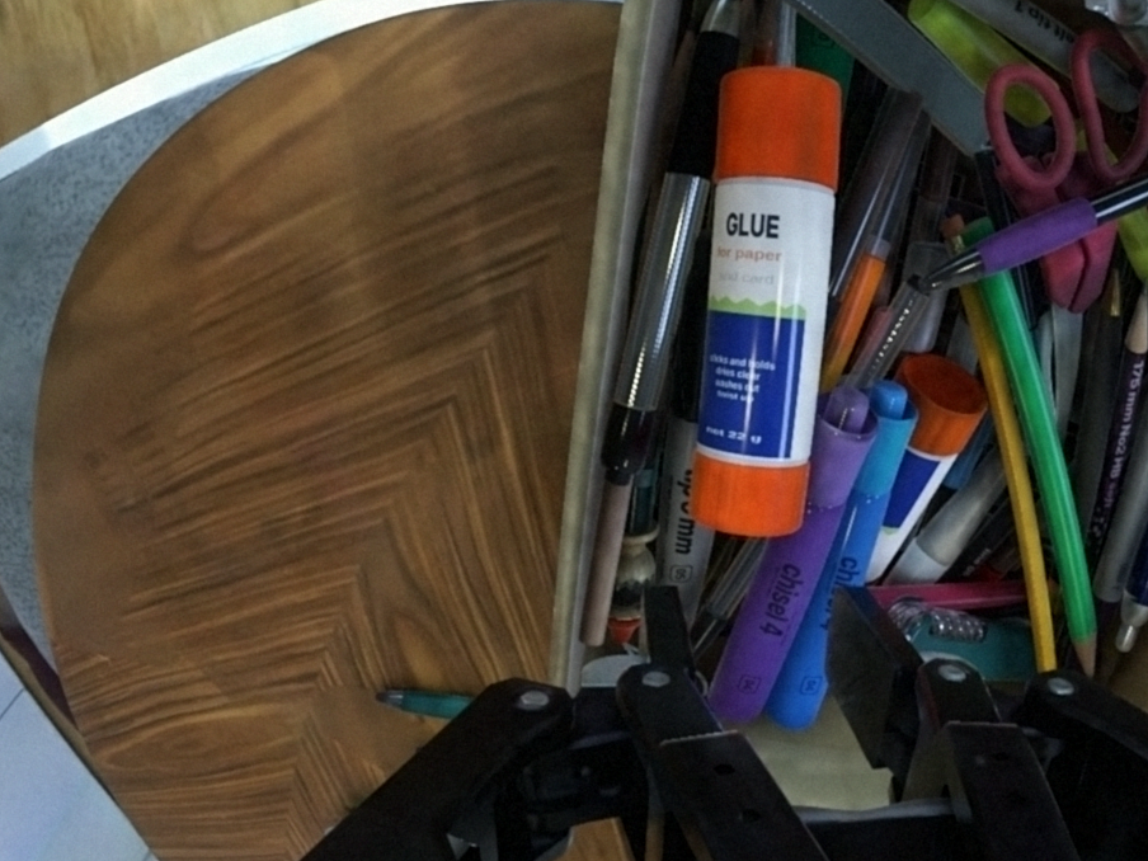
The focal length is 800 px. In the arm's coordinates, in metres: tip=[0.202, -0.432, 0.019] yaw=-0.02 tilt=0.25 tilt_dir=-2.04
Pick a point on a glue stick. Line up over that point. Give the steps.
Glue stick: at (781, 389)
Going straight down, the gripper lands at: (733, 420)
Offset right in the image ~ 0.003 m
Offset up in the image ~ 0.043 m
Image right, in the arm's axes = (cos(yaw), sin(yaw)) = (cos(-0.02), sin(-0.02)) = (1.000, -0.020)
Image up, in the arm's axes = (-sin(yaw), cos(yaw)) = (0.020, 1.000)
Move = offset right * image right + offset up * image up = 0.003 * (1.000, -0.020) + 0.043 * (0.020, 1.000) = (0.004, 0.043) m
Target = tip + move = (0.202, -0.432) + (0.004, 0.043) = (0.206, -0.389) m
Distance to move = sqrt(0.004**2 + 0.043**2) = 0.043 m
Lined up to begin with (within 0.02 m)? 0.043 >= 0.02, so no
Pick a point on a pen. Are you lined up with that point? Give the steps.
Pen: at (1134, 193)
Going straight down, the gripper lands at: (733, 420)
Offset right in the image ~ 0.097 m
Offset up in the image ~ 0.096 m
Image right, in the arm's axes = (cos(yaw), sin(yaw)) = (cos(-0.02), sin(-0.02)) = (1.000, -0.020)
Image up, in the arm's axes = (-sin(yaw), cos(yaw)) = (0.020, 1.000)
Move = offset right * image right + offset up * image up = 0.097 * (1.000, -0.020) + 0.096 * (0.020, 1.000) = (0.099, 0.094) m
Target = tip + move = (0.202, -0.432) + (0.099, 0.094) = (0.301, -0.338) m
Distance to move = sqrt(0.099**2 + 0.094**2) = 0.137 m
Lined up (within 0.02 m)? 0.137 >= 0.02, so no
